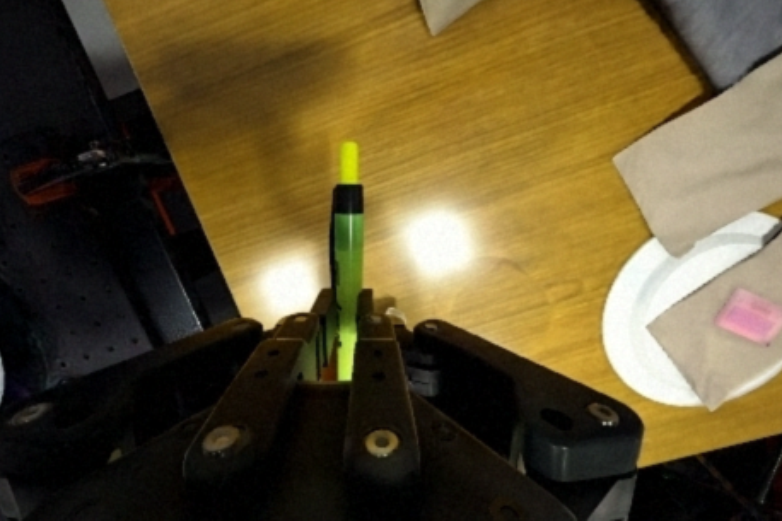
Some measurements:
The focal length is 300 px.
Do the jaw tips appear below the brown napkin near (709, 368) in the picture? no
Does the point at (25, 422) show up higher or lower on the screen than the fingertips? lower
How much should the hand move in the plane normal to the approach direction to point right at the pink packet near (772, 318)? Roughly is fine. right by 35 centimetres; down by 5 centimetres
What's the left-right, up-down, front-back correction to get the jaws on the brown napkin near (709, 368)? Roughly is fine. right by 32 centimetres; down by 10 centimetres; forward by 10 centimetres
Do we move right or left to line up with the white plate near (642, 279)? right
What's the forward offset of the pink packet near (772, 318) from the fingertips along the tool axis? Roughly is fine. 10 centimetres
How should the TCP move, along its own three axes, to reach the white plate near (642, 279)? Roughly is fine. right by 25 centimetres; down by 2 centimetres; forward by 11 centimetres
